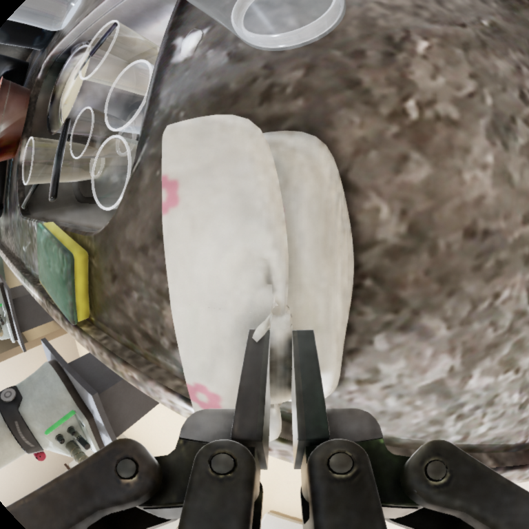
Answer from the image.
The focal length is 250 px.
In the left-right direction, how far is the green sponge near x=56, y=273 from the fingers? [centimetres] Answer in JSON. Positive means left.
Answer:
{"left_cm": 22.4}
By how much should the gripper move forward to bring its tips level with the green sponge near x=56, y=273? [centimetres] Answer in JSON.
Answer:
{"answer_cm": 10.0}
